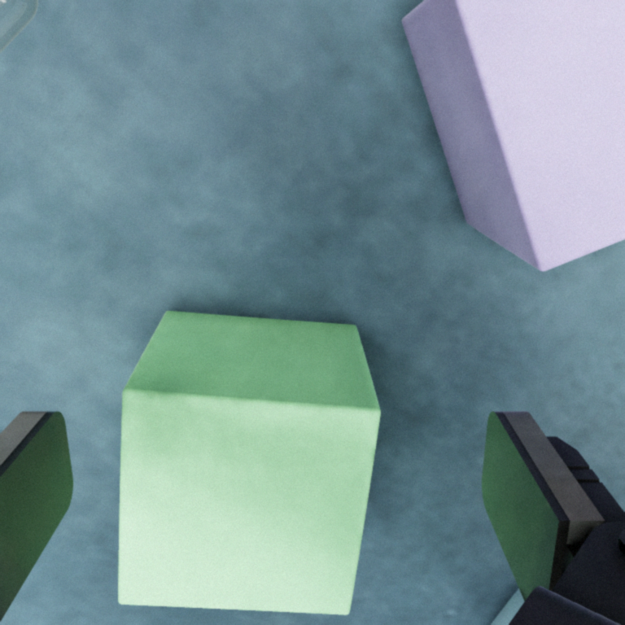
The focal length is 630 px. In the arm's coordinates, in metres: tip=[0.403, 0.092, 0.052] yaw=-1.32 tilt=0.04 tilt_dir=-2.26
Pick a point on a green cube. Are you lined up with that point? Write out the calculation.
Green cube: at (233, 470)
Where the gripper would land: (286, 292)
Error right in the image ≈ -0.014 m
Error up in the image ≈ -0.029 m
Image right, in the arm's axes = (cos(yaw), sin(yaw)) = (cos(-1.32), sin(-1.32)) = (0.248, -0.969)
Image up, in the arm's axes = (-sin(yaw), cos(yaw)) = (0.969, 0.248)
Move = error right · image right + error up · image up = -0.014 · (0.248, -0.969) + (-0.029) · (0.969, 0.248) = (-0.032, 0.006) m
Goal = tip + move = (0.403, 0.092) + (-0.032, 0.006) = (0.371, 0.098) m
Length of the move = √((-0.032)² + 0.006²) = 0.033 m
Lined up (within 0.02 m)? 0.033 ≥ 0.02, so no
